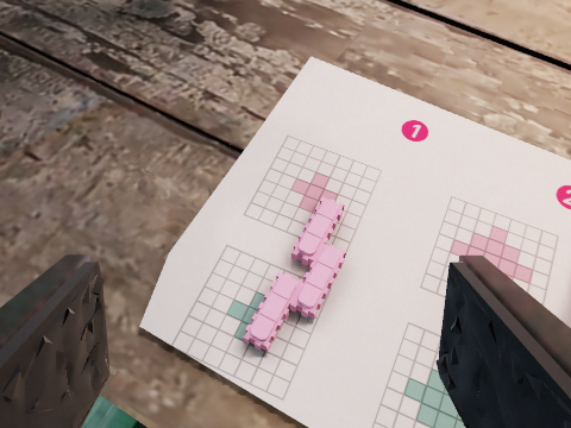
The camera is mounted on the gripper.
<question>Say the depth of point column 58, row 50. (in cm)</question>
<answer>Approx. 20.1 cm.</answer>
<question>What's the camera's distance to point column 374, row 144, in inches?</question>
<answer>Approx. 7.1 in.</answer>
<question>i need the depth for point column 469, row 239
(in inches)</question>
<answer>Approx. 6.5 in.</answer>
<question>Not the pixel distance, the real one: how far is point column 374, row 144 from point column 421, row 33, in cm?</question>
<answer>Approx. 6.1 cm.</answer>
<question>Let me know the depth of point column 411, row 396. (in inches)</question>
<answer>Approx. 5.6 in.</answer>
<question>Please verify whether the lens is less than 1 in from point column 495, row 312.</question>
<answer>No.</answer>
